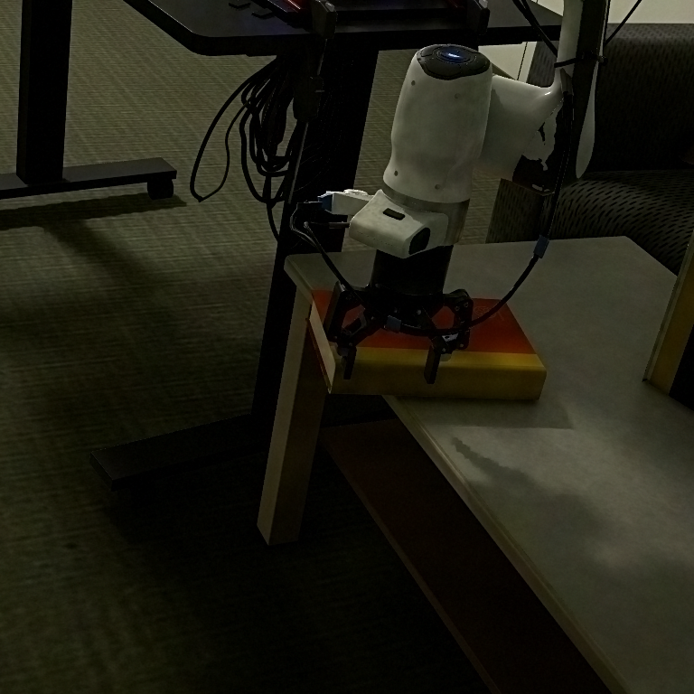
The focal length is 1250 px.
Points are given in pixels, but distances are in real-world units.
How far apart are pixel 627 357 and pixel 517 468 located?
1.044ft

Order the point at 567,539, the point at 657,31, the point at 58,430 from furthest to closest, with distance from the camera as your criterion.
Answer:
the point at 657,31 → the point at 58,430 → the point at 567,539

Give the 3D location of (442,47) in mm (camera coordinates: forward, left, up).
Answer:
(1169, -89, 281)

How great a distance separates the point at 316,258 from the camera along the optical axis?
5.313 ft

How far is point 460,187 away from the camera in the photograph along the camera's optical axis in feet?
3.888

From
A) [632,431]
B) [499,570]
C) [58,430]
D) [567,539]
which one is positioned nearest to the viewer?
[567,539]

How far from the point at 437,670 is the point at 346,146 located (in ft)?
2.337

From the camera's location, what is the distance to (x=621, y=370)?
1.502 m

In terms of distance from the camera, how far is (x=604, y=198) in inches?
81.07

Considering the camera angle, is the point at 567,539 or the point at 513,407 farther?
the point at 513,407

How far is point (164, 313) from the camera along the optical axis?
7.592ft

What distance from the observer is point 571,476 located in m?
1.293

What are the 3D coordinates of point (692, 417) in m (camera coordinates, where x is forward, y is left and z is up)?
(1.437, -0.398, -0.081)

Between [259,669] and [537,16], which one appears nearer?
[259,669]

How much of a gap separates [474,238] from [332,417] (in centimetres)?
96.9

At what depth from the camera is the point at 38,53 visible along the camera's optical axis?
2389mm

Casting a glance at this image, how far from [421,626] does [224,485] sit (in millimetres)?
388

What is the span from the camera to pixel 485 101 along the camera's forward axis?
3.791 ft

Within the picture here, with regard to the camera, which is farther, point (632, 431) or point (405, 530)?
point (405, 530)

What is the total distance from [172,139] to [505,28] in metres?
1.521

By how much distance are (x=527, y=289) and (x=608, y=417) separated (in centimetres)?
29.3

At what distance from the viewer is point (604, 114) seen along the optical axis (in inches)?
84.31

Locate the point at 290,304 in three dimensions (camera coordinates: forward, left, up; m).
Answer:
(1.795, 0.081, 0.062)
